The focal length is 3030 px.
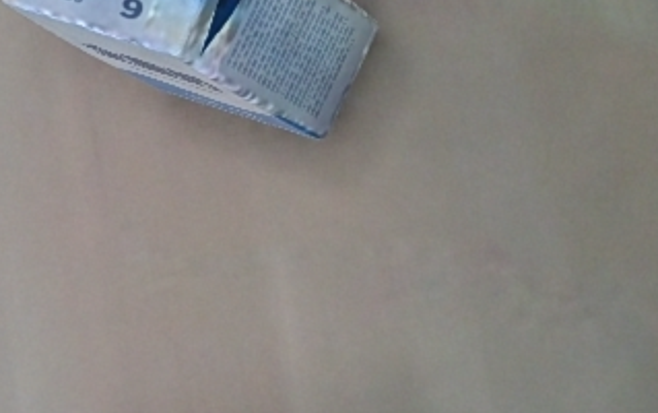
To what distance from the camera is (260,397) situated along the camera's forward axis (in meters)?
0.905

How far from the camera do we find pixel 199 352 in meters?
0.917

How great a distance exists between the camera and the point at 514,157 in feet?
2.914

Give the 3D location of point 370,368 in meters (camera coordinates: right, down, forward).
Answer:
(0.012, 0.048, 0.892)

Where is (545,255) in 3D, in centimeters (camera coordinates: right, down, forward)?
(6.2, 1.4, 87.8)

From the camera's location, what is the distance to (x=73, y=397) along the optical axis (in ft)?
3.056

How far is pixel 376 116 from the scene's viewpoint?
0.910 metres

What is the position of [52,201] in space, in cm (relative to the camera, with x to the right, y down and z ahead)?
(-8.7, -0.2, 95.0)

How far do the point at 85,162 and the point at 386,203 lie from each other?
105 mm

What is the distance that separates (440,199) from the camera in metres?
0.895

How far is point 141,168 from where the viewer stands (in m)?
0.939

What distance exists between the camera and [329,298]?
2.963 ft

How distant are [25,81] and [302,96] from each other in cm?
11.5

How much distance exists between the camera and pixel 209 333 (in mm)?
917
